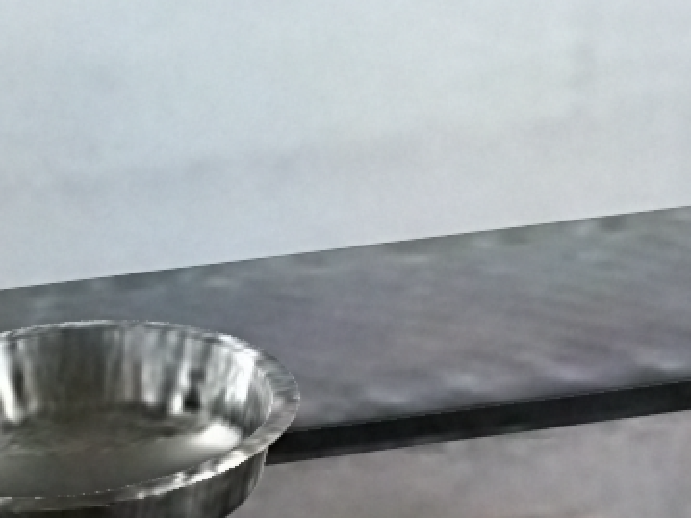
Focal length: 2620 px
Range to the silver frying pan at 181,418? -> 78.5 centimetres
From the camera's viewpoint, is the spot at 25,389 closer in than the spot at 101,503? -> No
Less than 100 centimetres from the camera: is that where the spot at 110,463 is? -> Yes
What is the true 3D distance from the silver frying pan at 181,418 to the spot at 110,463? -> 3.3 centimetres
